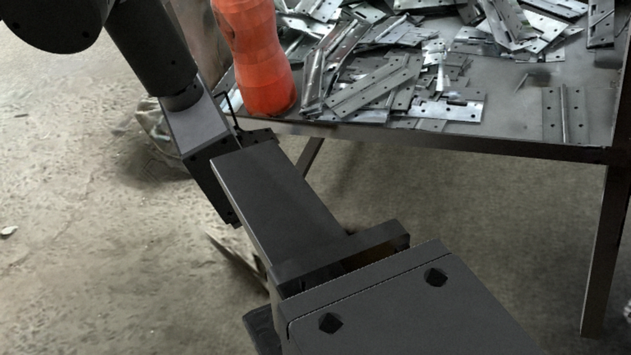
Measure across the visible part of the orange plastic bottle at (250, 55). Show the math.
True size: about 7.4 cm
Endpoints: (233, 61), (280, 45)
Size in pixels = sqrt((280 - 233)^2 + (61 - 45)^2) = 50 px
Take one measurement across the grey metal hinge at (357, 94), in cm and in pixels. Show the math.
True size: about 13.0 cm
Endpoints: (331, 110), (405, 67)
Size in pixels = sqrt((405 - 331)^2 + (110 - 67)^2) = 86 px
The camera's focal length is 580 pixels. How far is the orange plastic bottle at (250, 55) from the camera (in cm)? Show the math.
Distance from the camera = focal length * true size / size in pixels = 580 * 7.4 / 50 = 85.8 cm
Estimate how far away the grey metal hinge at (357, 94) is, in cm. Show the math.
Distance from the camera = focal length * true size / size in pixels = 580 * 13.0 / 86 = 87.7 cm
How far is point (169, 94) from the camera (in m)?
0.47
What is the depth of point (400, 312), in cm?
12.4
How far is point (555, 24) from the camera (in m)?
0.88
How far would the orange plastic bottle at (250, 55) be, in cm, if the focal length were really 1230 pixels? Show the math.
Distance from the camera = focal length * true size / size in pixels = 1230 * 7.4 / 50 = 182.0 cm
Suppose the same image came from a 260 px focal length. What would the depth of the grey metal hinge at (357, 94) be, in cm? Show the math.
Distance from the camera = focal length * true size / size in pixels = 260 * 13.0 / 86 = 39.3 cm
